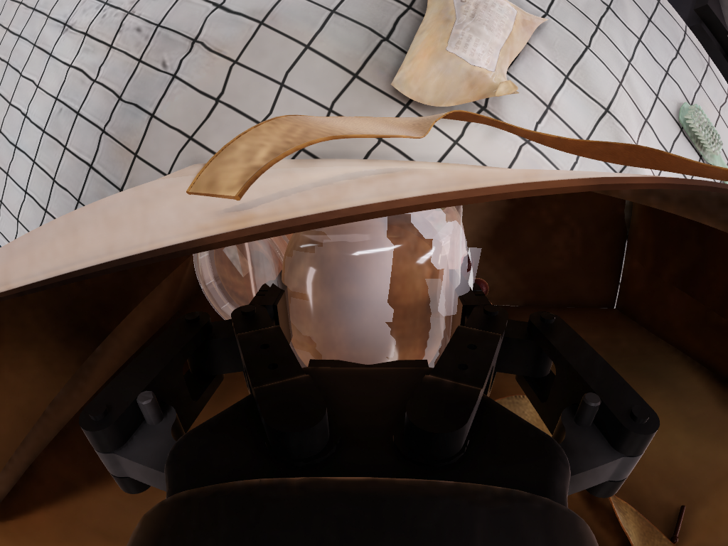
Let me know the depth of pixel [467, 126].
~26.2 cm
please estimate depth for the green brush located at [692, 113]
~22.7 cm
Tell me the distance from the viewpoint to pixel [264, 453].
~6.1 cm
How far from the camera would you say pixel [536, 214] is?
~27.6 cm
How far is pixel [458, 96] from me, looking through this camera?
~23.4 cm
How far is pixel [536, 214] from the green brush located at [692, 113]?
~22.4 cm
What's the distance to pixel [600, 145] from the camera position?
~11.3 cm
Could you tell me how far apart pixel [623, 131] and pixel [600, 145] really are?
~21.0 cm
